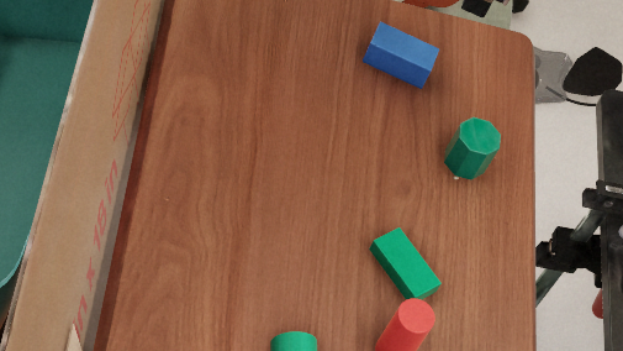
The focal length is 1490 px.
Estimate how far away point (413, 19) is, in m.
1.40
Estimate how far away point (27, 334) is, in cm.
96.0
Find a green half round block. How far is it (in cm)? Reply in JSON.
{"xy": [284, 350], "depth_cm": 113.3}
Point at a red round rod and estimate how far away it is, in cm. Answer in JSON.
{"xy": [415, 312], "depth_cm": 114.2}
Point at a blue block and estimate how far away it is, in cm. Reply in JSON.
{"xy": [412, 51], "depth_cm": 134.0}
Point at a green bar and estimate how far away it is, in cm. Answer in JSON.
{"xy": [415, 277], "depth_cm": 121.6}
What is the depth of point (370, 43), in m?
1.33
